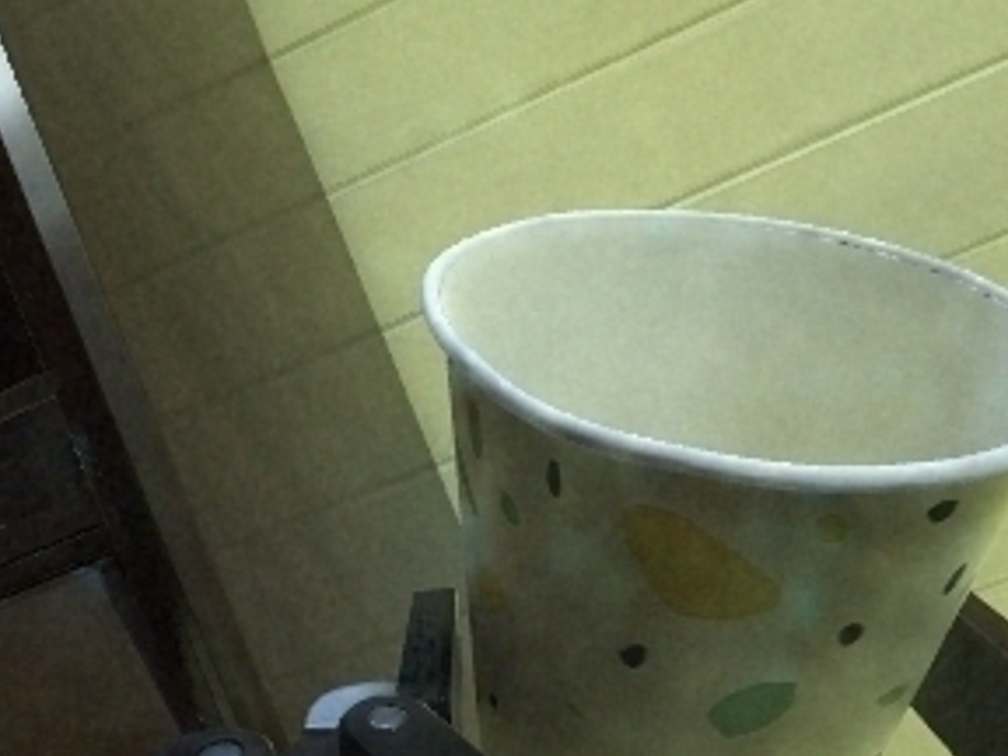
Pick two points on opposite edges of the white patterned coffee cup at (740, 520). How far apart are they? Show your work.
True size ≈ 7.2 cm
Opposite edges: (437, 343), (943, 640)
Size in the image = √((943 - 437)² + (640 - 343)²) = 587 px
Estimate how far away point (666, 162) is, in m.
0.51
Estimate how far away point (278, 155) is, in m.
0.45
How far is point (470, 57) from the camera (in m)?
0.52
